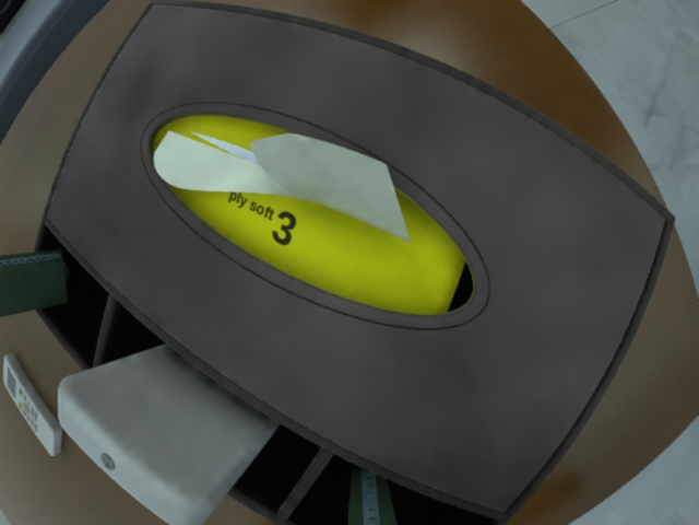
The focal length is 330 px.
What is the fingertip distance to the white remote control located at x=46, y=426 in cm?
36.9 cm.

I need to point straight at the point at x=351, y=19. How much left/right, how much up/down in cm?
Left by 0.6 cm; up by 24.7 cm.

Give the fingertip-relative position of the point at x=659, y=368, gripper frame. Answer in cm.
Right by 21.6 cm; up by 0.8 cm; forward by 4.3 cm.

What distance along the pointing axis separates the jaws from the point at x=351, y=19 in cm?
10.3 cm.

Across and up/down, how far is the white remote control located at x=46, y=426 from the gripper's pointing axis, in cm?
Left by 34.1 cm; down by 10.3 cm.

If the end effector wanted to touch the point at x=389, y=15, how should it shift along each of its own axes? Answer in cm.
Right by 2.0 cm; up by 24.9 cm; forward by 10.0 cm.

